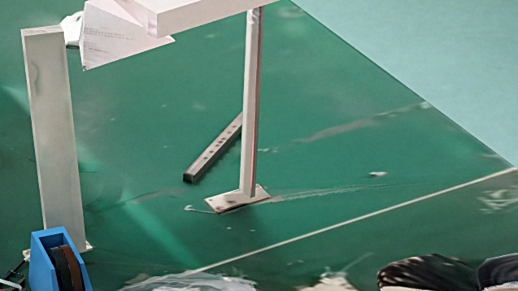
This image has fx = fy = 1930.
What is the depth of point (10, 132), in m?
3.159
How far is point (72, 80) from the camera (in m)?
3.310
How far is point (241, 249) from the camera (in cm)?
292.2
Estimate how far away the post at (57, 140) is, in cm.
284.7
